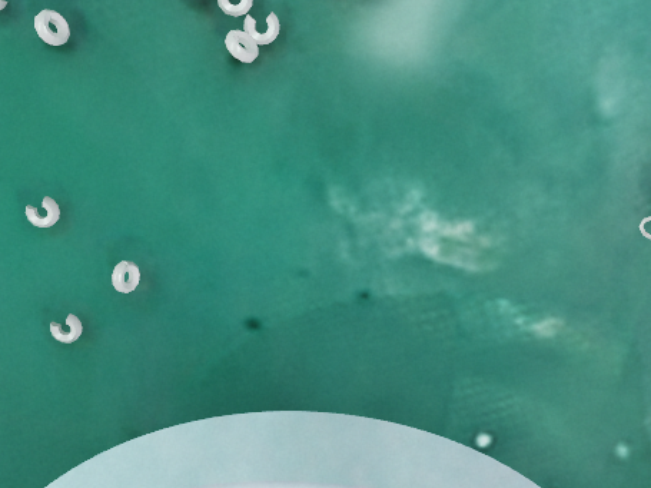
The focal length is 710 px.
In camera coordinates, pixel <70, 385> has a depth of 6 inches.
From the lens, the white broken ring at <62, 335> is about 5 inches away.
The depth of pixel <583, 481> is 6 inches.
The vector from pixel <47, 119> to pixel <474, 188> has a length of 3 inches.
The estimated depth of pixel <601, 367> from the camera is 5 inches.
